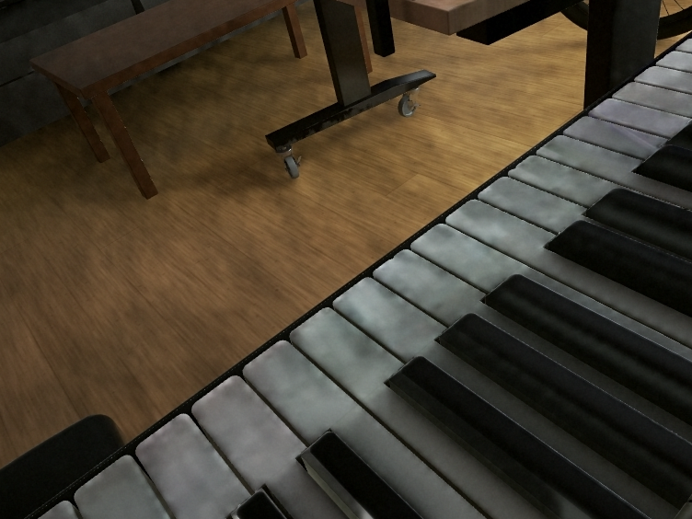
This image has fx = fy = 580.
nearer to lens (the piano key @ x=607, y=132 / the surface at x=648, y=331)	The surface at x=648, y=331.
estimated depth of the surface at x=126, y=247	1733 mm.
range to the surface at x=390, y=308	237 mm.
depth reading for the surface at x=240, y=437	204 mm.
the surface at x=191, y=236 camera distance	1698 mm.
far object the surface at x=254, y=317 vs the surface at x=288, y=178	The surface at x=288, y=178.
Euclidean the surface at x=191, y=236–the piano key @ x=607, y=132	1516 mm.
